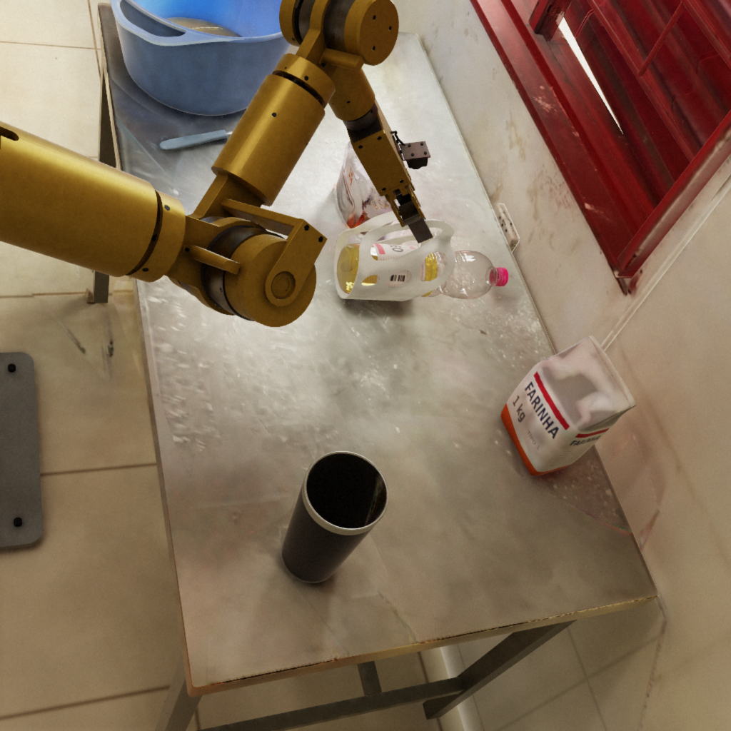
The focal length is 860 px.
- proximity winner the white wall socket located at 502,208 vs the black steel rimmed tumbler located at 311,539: the black steel rimmed tumbler
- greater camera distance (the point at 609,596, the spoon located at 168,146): the spoon located at 168,146
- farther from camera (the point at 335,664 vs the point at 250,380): the point at 250,380
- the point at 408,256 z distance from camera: 117.5 cm
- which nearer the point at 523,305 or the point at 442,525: the point at 442,525
